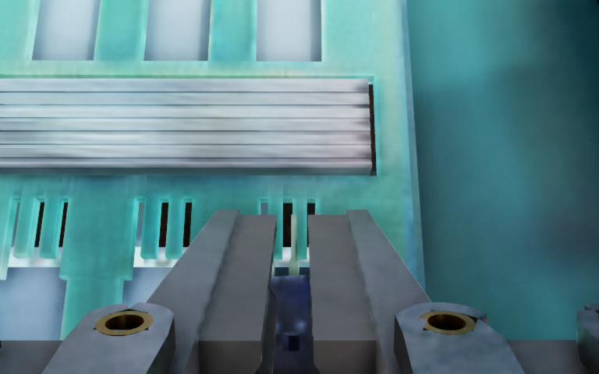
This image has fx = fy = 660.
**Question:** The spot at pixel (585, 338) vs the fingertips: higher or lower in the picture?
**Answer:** In the picture, the spot at pixel (585, 338) appears lower than the fingertips.

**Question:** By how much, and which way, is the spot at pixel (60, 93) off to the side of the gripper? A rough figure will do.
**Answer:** Left by 2 inches.

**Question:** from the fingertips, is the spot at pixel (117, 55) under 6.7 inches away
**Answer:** Yep.

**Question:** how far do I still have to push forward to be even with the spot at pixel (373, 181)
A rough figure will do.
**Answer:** Roughly 1 inch.

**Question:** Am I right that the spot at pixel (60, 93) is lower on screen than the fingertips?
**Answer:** Nope.

